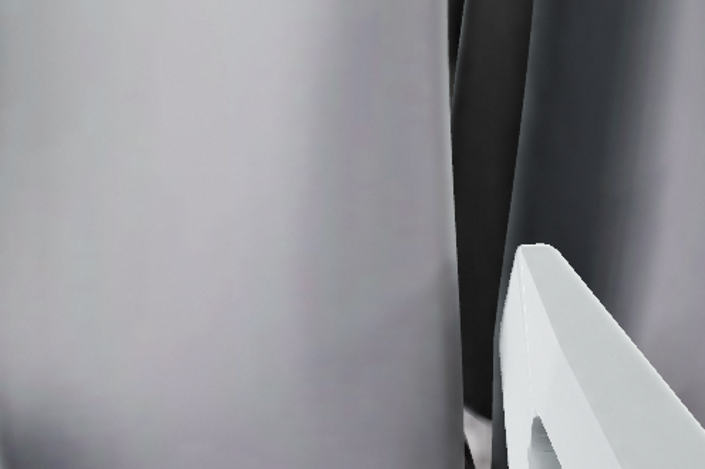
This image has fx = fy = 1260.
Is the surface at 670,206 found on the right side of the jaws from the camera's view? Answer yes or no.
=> Yes.
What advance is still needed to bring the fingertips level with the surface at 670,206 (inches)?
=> 0.8 inches.
